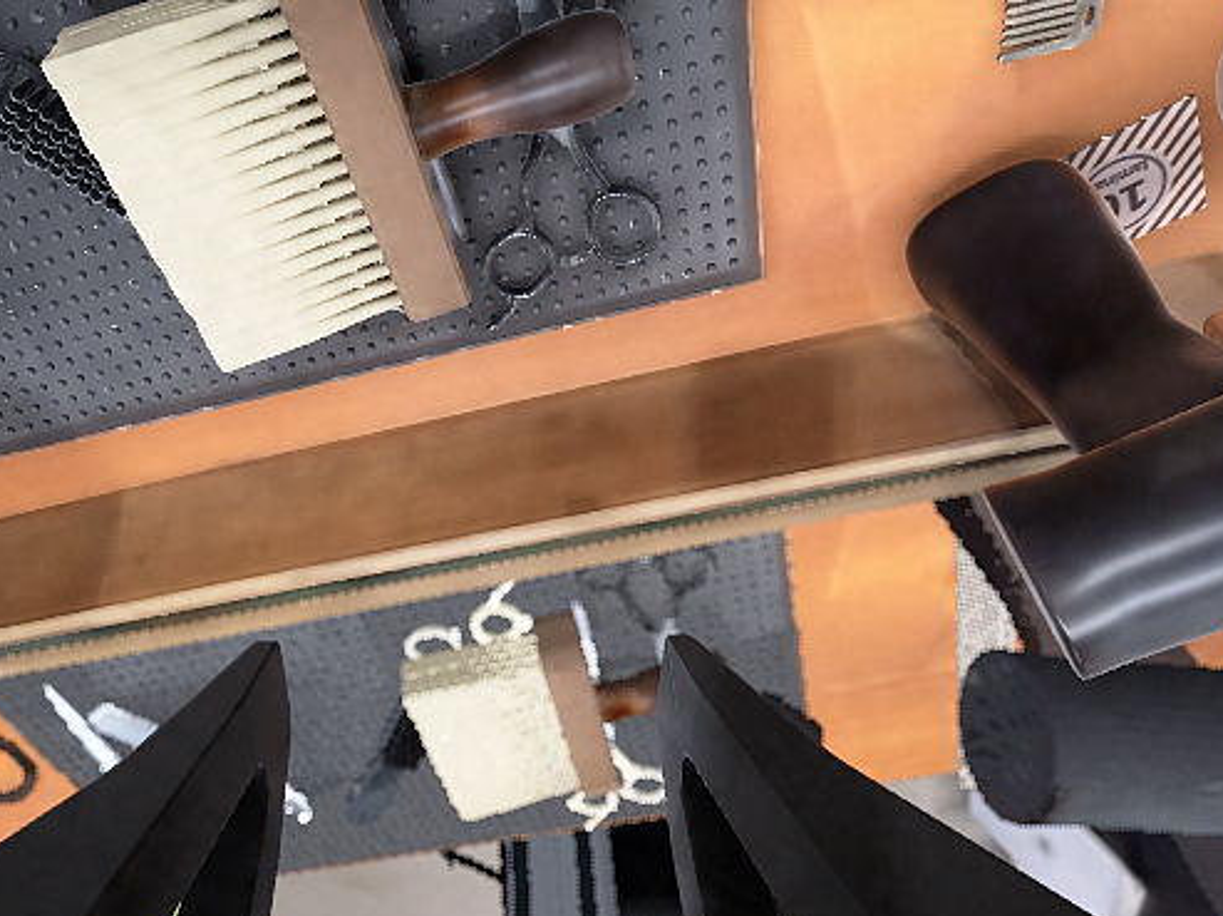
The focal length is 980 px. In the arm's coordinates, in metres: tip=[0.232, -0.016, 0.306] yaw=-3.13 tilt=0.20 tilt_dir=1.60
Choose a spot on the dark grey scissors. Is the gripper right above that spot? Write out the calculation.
Dark grey scissors: at (586, 167)
Where the gripper would land: (461, 5)
Error right in the image ~ 0.039 m
Error up in the image ~ -0.045 m
Image right, in the arm's axes = (cos(yaw), sin(yaw)) = (cos(-3.13), sin(-3.13)) = (-1.000, -0.012)
Image up, in the arm's axes = (-sin(yaw), cos(yaw)) = (0.012, -1.000)
Move = error right * image right + error up * image up = 0.039 * (-1.000, -0.012) + (-0.045) * (0.012, -1.000) = (-0.040, 0.045) m
Target = tip + move = (0.232, -0.016) + (-0.040, 0.045) = (0.192, 0.029) m
Length of the move = sqrt((-0.040)**2 + 0.045**2) = 0.060 m
Lined up (within 0.02 m)? 0.060 >= 0.02, so no
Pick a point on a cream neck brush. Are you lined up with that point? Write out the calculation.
Cream neck brush: at (189, 110)
Where the gripper would land: (461, 5)
Error right in the image ~ -0.074 m
Error up in the image ~ -0.011 m
Image right, in the arm's axes = (cos(yaw), sin(yaw)) = (cos(-3.13), sin(-3.13)) = (-1.000, -0.012)
Image up, in the arm's axes = (-sin(yaw), cos(yaw)) = (0.012, -1.000)
Move = error right * image right + error up * image up = -0.074 * (-1.000, -0.012) + (-0.011) * (0.012, -1.000) = (0.074, 0.012) m
Target = tip + move = (0.232, -0.016) + (0.074, 0.012) = (0.306, -0.004) m
Length of the move = sqrt(0.074**2 + 0.012**2) = 0.075 m
Lined up (within 0.02 m)? 0.075 >= 0.02, so no
